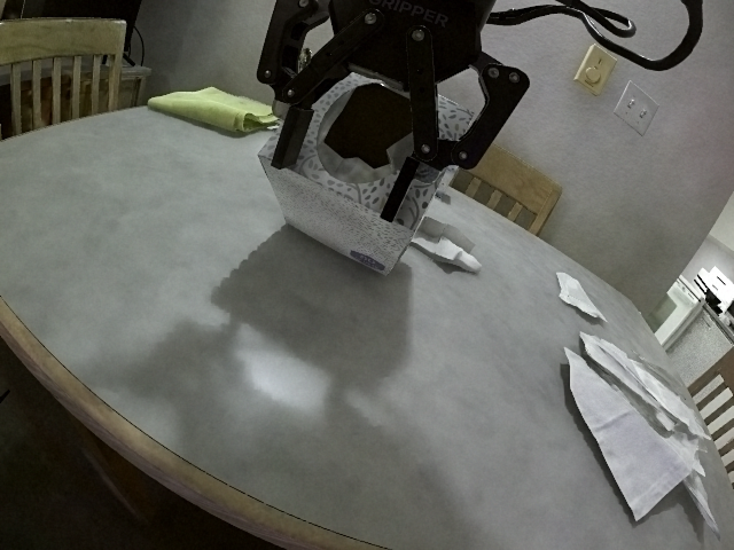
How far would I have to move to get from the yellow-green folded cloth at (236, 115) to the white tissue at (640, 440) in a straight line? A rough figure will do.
Close to 67 centimeters.
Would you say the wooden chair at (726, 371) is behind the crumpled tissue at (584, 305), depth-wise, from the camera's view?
Yes
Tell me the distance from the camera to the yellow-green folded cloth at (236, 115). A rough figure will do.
Roughly 46 centimeters from the viewpoint.
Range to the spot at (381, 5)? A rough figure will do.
The camera is 13 centimeters from the spot at (381, 5).
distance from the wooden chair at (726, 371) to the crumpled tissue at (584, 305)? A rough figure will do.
My estimate is 74 centimeters.
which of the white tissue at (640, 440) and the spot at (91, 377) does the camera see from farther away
The white tissue at (640, 440).
